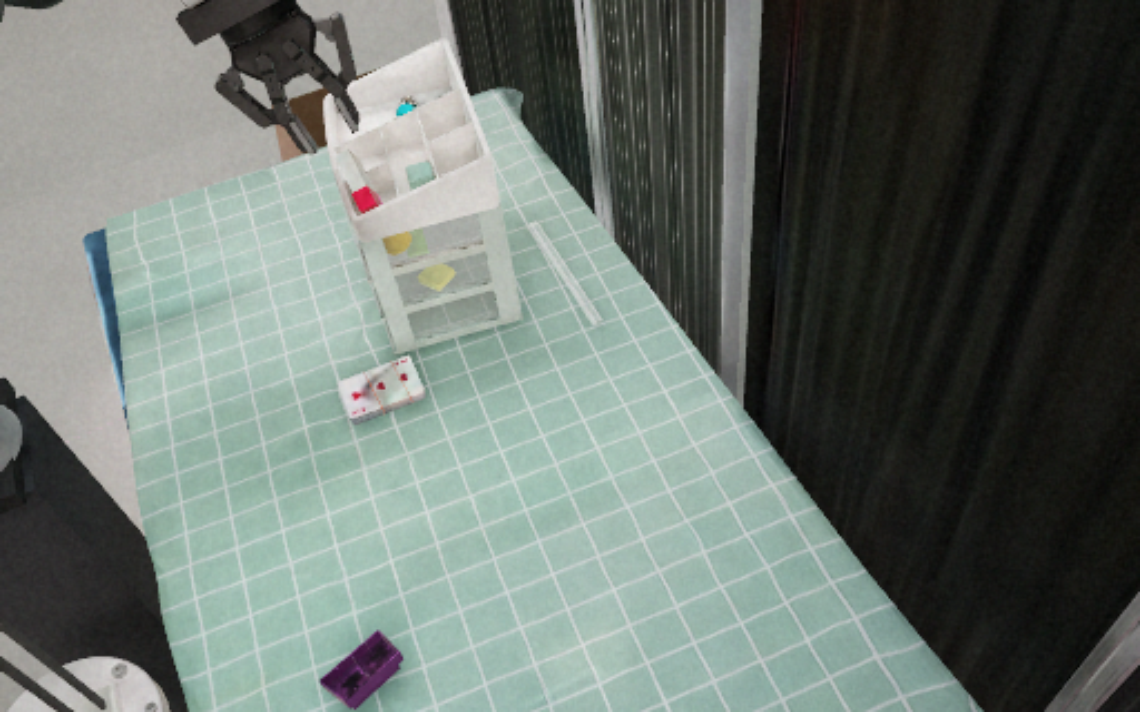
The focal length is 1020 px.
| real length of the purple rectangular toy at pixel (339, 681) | 6 centimetres |
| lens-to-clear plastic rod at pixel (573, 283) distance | 119 centimetres |
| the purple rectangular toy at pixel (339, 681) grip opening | 4 centimetres |
